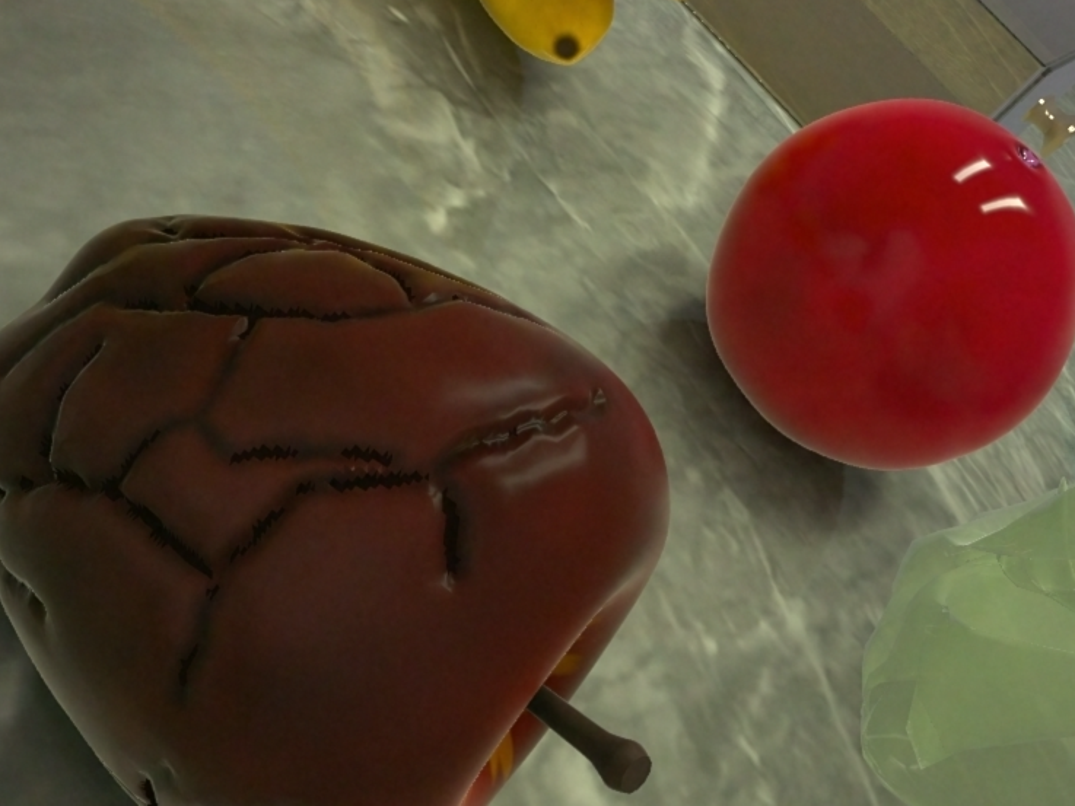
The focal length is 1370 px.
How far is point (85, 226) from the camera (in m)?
0.20
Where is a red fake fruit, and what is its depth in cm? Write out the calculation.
Pixel: (959, 308)
Endpoints: (814, 451), (983, 115)
Apparent span = sqrt((983 - 814)^2 + (451 - 115)^2) = 376 px
Actual span: about 7.0 cm
Distance = focal length * actual span / apparent span = 1370 * 7.0 / 376 = 25.5 cm
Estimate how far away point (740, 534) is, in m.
0.25
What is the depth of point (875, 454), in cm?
26.1
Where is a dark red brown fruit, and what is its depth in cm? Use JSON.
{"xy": [228, 455], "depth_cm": 11.5}
